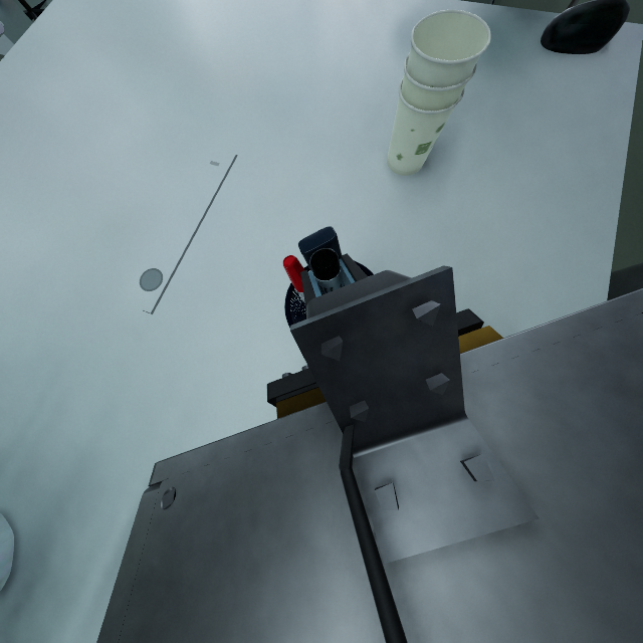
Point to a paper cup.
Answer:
(418, 124)

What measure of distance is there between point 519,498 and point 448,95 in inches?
13.70

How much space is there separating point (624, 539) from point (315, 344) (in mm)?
56

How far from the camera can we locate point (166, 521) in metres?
0.049

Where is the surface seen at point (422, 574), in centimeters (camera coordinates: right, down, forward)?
(1.7, 4.3, 3.3)

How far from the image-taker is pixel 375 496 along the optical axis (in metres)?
0.039

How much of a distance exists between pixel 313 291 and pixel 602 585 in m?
0.100

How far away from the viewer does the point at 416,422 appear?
4.3cm

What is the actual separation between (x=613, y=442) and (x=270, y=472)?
0.070m

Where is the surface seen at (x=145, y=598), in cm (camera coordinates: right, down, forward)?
(-3.8, 6.0, 4.1)

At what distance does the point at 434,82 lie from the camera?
0.660 feet

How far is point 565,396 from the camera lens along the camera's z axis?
0.041 meters

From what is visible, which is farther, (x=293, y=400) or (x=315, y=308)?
(x=293, y=400)

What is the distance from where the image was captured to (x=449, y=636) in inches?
1.13

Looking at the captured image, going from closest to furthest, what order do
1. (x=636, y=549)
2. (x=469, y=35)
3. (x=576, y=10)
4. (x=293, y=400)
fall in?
(x=636, y=549) → (x=293, y=400) → (x=469, y=35) → (x=576, y=10)

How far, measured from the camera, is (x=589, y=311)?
0.164 ft

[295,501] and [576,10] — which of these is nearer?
[295,501]

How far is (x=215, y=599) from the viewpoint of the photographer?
0.038m
